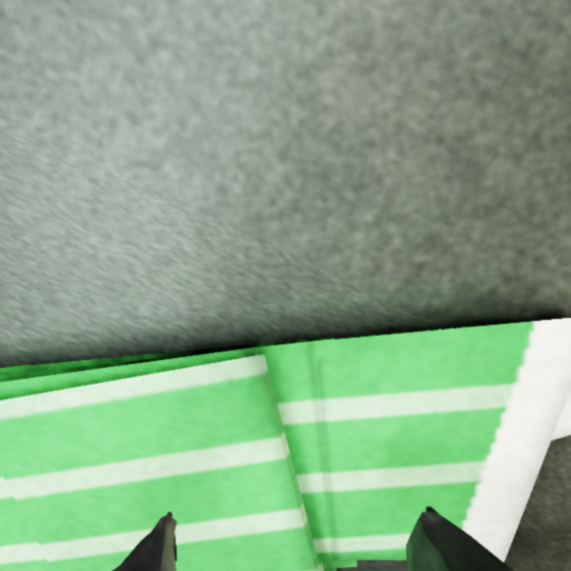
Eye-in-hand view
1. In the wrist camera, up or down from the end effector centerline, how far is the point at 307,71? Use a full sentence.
In the tool frame, the up-or-down offset from the tool line to the point at 307,71 is 8.1 cm up.
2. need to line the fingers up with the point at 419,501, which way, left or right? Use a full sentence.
In the photo, the point at 419,501 is found to the right of the gripper.
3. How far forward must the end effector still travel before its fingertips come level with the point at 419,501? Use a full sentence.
The fingertips would come level with the point at 419,501 after a forward move of 4.2 cm.
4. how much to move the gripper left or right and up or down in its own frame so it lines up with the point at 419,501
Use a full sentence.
The in-plane displacement from the gripper axis to the point at 419,501 amounts to 3.9 cm right and 3.5 cm down.
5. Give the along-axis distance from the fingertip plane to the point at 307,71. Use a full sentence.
For the fingertips to be even with the point at 307,71, the arm must advance 4.9 cm.
